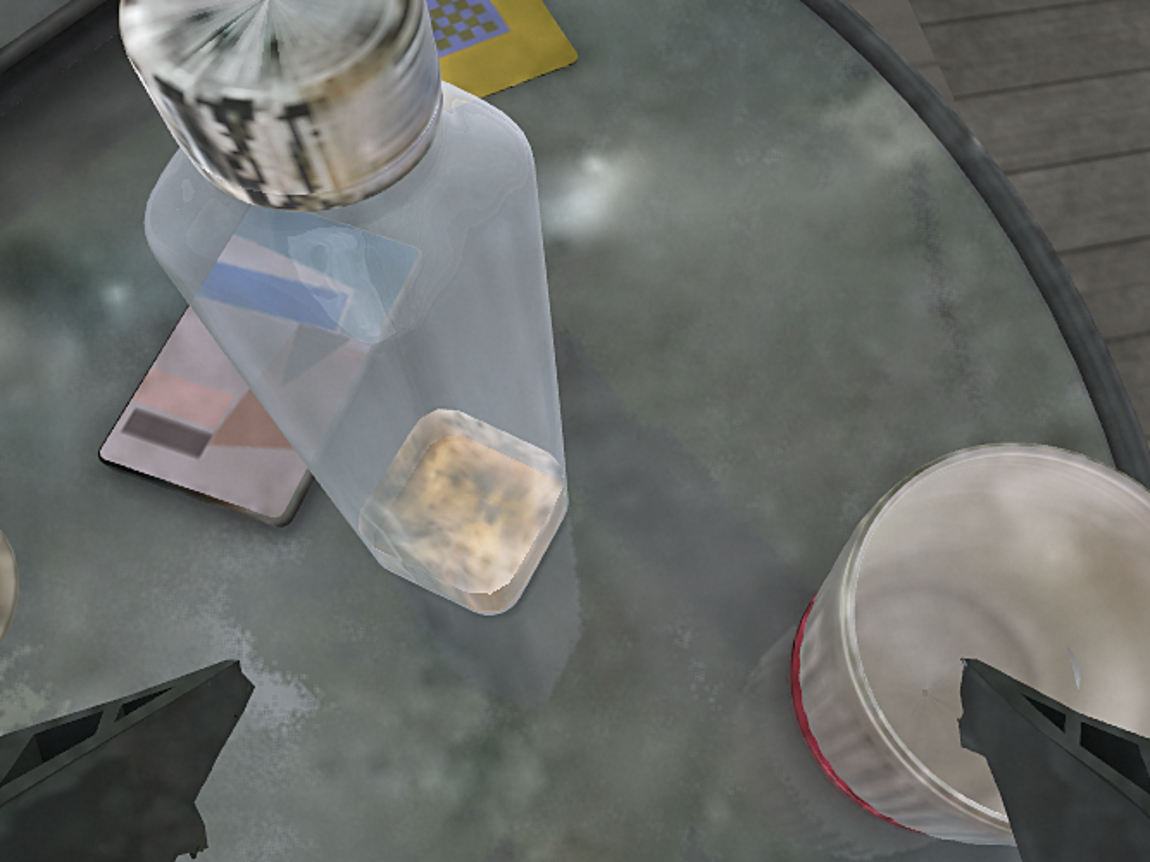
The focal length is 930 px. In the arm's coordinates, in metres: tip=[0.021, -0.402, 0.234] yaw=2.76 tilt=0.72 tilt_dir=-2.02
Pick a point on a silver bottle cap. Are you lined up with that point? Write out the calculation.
Silver bottle cap: at (357, 69)
Going straight down, the gripper lands at: (605, 809)
Offset right in the image ≈ -0.032 m
Offset up in the image ≈ 0.074 m
Image right, in the arm's axes = (cos(yaw), sin(yaw)) = (cos(2.76), sin(2.76)) = (-0.928, 0.372)
Image up, in the arm's axes = (-sin(yaw), cos(yaw)) = (-0.372, -0.928)
Move = offset right × image right + offset up × image up = -0.032 × (-0.928, 0.372) + 0.074 × (-0.372, -0.928) = (0.002, -0.081) m
Target = tip + move = (0.021, -0.402) + (0.002, -0.081) = (0.023, -0.483) m
Length of the move = √(0.002² + (-0.081)²) = 0.081 m
Lined up (within 0.02 m)? 0.081 ≥ 0.02, so no
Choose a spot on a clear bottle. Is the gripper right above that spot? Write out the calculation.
Clear bottle: at (375, 395)
Going straight down, the gripper lands at: (605, 809)
Offset right in the image ≈ -0.038 m
Offset up in the image ≈ 0.056 m
Image right, in the arm's axes = (cos(yaw), sin(yaw)) = (cos(2.76), sin(2.76)) = (-0.928, 0.372)
Image up, in the arm's axes = (-sin(yaw), cos(yaw)) = (-0.372, -0.928)
Move = offset right × image right + offset up × image up = -0.038 × (-0.928, 0.372) + 0.056 × (-0.372, -0.928) = (0.014, -0.066) m
Target = tip + move = (0.021, -0.402) + (0.014, -0.066) = (0.035, -0.468) m
Length of the move = √(0.014² + (-0.066)²) = 0.067 m
Lined up (within 0.02 m)? 0.067 ≥ 0.02, so no
